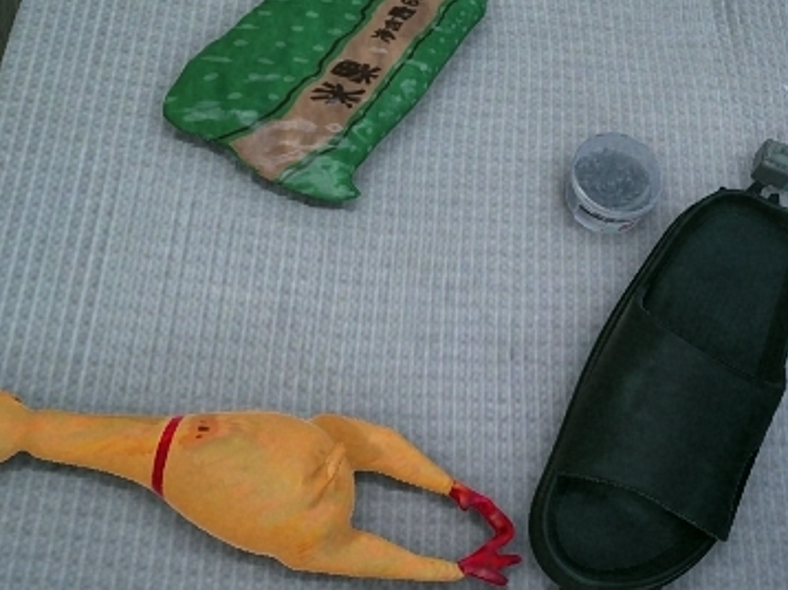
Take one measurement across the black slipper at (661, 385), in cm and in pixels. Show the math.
True span ≈ 10.8 cm
Opposite edges: (587, 357), (769, 426)
Span in the image = √((769 - 587)² + (426 - 357)²) = 195 px
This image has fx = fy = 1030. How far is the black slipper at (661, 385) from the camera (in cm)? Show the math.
Depth = focal length × true span / span in the image = 1030 × 10.8 / 195 = 57.0 cm
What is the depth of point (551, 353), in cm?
62.7
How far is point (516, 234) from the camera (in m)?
0.661
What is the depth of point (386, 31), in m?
0.687
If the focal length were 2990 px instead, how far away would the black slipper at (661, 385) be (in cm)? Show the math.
Depth = focal length × true span / span in the image = 2990 × 10.8 / 195 = 165.6 cm
